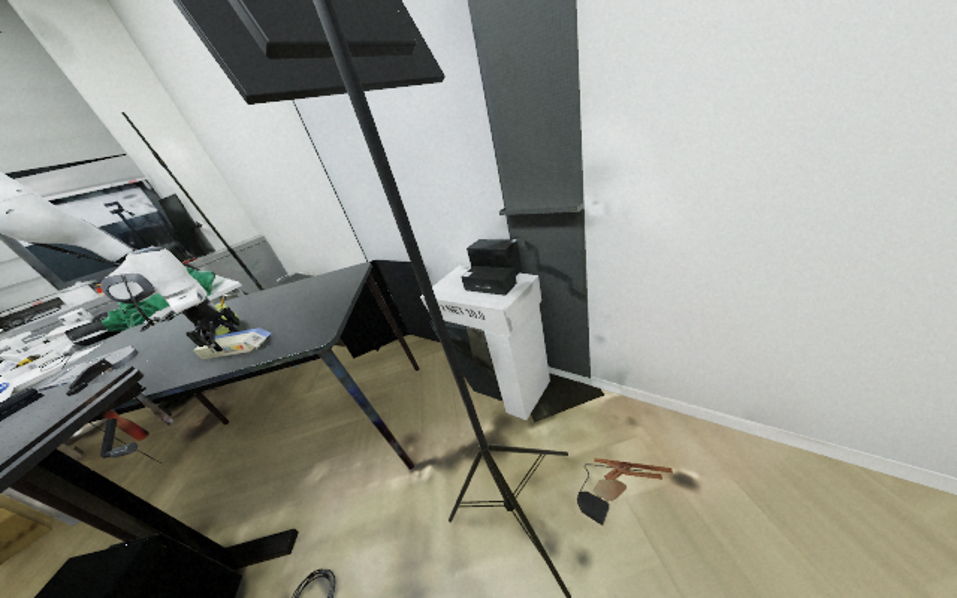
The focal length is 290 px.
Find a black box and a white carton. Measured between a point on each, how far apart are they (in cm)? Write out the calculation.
Black box: pixel (485, 251), depth ≈ 118.3 cm
White carton: pixel (519, 305), depth ≈ 109.6 cm
Gap across the image ≈ 25.7 cm
Depth gap = 118.3 − 109.6 = 8.7 cm
Distance = √(gap across the image² + depth gap²) = √(25.7² + 8.7²) = 27.1 cm
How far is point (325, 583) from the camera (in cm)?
100.0
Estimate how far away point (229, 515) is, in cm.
129.6
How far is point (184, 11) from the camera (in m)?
0.285
